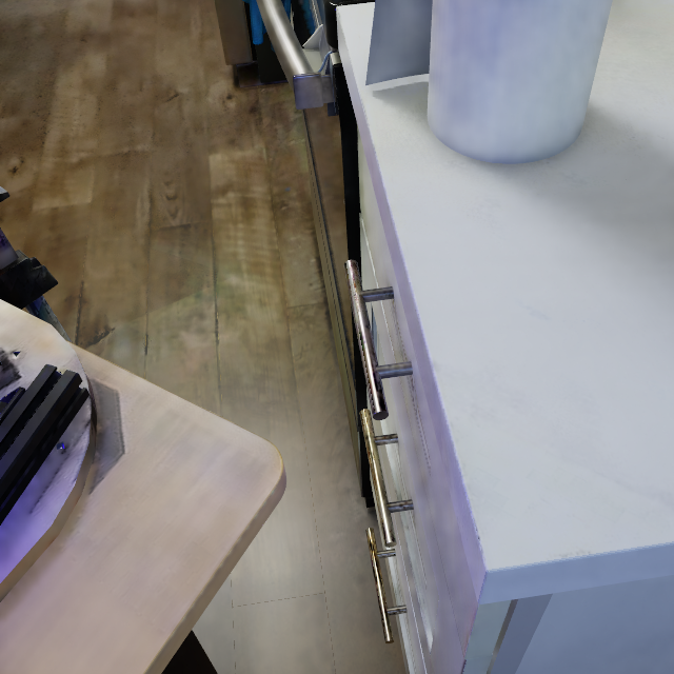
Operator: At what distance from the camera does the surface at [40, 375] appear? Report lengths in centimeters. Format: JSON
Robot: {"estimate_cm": 46.2}
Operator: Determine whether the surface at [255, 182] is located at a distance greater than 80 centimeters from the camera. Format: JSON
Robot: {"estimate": true}
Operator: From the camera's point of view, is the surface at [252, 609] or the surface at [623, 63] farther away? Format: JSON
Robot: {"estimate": "surface at [252, 609]"}
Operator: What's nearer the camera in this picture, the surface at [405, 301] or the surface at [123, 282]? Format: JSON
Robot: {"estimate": "surface at [405, 301]"}
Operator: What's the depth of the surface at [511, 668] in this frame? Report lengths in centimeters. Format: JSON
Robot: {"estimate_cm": 50.7}
